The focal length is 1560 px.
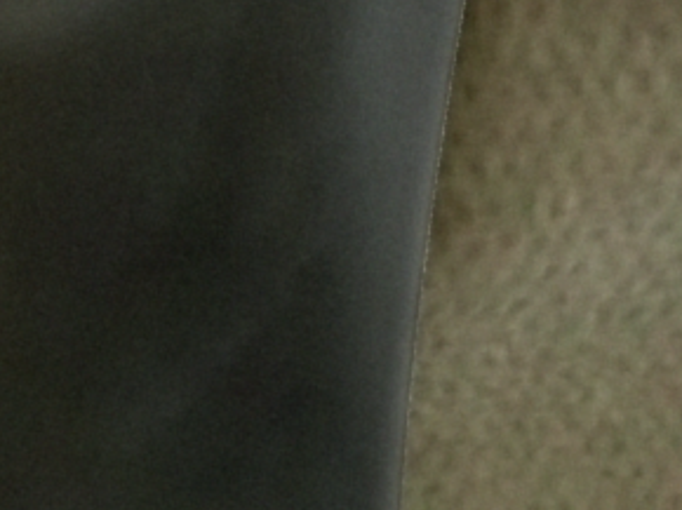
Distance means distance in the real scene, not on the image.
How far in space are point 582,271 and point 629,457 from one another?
0.086 ft

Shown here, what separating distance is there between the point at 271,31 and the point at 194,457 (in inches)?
1.43

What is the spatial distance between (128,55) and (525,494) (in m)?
0.075

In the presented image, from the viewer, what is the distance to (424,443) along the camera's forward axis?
16.1 cm

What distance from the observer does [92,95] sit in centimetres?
11.4

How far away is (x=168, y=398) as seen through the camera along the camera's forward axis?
12.4 cm

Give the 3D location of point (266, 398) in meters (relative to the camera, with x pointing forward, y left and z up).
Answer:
(0.126, 0.006, -0.012)

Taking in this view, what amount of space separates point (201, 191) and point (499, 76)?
1.38 inches

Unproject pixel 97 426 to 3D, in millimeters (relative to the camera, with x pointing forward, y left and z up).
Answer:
(125, 20, -14)

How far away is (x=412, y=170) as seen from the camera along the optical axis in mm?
121

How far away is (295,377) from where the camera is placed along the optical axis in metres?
0.126

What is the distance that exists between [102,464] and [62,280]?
0.017 meters

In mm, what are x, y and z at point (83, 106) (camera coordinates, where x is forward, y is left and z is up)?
(114, 19, 11)

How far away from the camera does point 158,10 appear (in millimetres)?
111

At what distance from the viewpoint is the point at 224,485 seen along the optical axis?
12.9cm

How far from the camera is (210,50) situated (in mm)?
113

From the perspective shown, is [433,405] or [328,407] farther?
[433,405]

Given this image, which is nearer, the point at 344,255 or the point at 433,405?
the point at 344,255

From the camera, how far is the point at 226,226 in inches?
4.68

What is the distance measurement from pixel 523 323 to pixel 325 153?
42 millimetres
